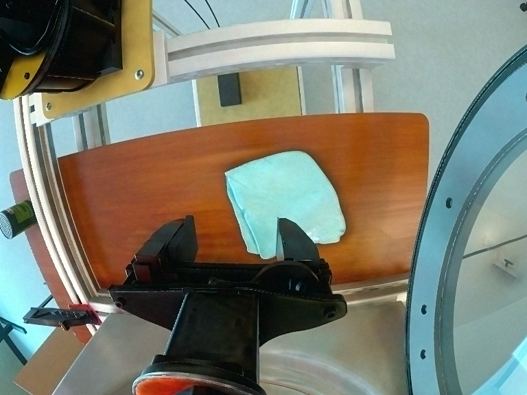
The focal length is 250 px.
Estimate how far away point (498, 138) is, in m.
0.089
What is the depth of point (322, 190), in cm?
25.0
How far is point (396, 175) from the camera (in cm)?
25.2
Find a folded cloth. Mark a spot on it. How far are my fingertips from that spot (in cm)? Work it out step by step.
Where the fingertips would meet: at (236, 234), depth ≈ 15.5 cm
Folded cloth: at (248, 189), depth ≈ 25.2 cm
Ahead = object depth − fingertip depth = 25.2 − 15.5 = 9.7 cm
Right of the fingertips ≈ 0.1 cm
Down from the fingertips ≈ -3.1 cm
Total distance = √(ahead² + right² + down²) = √(9.7² + 0.1² + (-3.1)²) = 10.2 cm
